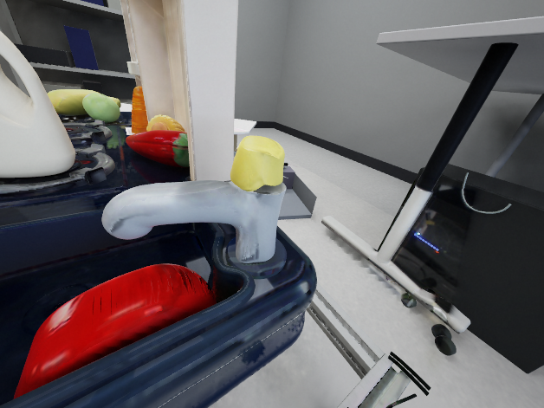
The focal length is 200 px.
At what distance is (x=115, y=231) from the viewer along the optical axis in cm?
6.8

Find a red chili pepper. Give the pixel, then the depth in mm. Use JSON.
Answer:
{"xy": [160, 144], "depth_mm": 168}

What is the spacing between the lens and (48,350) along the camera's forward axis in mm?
61

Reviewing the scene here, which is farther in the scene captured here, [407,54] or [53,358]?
[407,54]

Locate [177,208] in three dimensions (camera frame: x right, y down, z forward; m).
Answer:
(-0.033, 0.001, 0.070)

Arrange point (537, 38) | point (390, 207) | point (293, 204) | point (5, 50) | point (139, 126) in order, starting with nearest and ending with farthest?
point (5, 50), point (139, 126), point (537, 38), point (293, 204), point (390, 207)

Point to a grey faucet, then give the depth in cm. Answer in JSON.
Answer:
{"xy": [255, 161], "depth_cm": 7.3}

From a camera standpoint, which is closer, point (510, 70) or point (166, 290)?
point (166, 290)

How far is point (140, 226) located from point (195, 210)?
0.019m

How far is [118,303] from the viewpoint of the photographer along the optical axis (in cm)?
6.9

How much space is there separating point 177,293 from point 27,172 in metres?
0.134

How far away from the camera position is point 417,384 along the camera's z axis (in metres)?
0.272

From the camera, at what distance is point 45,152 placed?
0.401ft

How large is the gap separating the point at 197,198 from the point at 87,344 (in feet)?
0.179

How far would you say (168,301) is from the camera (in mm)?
74

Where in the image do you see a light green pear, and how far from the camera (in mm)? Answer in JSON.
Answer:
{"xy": [92, 106], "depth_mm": 262}

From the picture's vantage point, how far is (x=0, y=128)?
10.8cm

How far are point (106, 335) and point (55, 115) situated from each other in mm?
139

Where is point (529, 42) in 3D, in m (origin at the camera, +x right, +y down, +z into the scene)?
(0.526, -0.331, 0.412)

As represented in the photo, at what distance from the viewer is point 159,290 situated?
0.248ft
